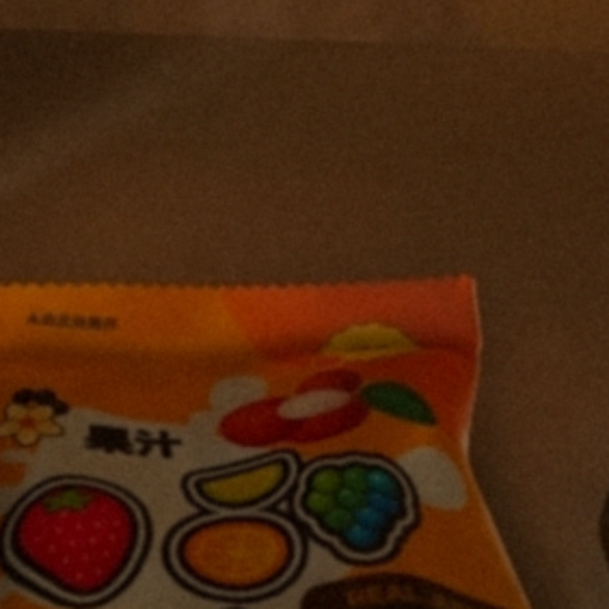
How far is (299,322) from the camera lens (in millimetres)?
173

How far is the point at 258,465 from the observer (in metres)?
0.148

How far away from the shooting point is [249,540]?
137 mm

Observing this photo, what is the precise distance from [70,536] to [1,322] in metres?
0.048

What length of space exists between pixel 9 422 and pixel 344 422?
0.052 m

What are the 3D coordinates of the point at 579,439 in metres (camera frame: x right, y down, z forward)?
(0.050, 0.024, 0.182)

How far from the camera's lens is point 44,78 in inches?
12.40

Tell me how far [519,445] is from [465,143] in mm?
125

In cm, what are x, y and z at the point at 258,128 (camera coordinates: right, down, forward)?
(-1.4, -5.5, 28.6)

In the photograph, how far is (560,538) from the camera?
164 mm

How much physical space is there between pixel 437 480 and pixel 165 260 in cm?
10.2

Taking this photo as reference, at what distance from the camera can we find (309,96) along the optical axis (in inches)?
12.11

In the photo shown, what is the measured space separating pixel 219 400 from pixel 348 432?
0.085 ft

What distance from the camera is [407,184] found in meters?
0.259

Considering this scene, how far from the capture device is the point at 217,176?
0.261m

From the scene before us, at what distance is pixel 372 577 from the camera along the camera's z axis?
0.128 metres

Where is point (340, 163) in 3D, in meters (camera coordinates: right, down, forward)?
(0.010, -0.041, 0.269)
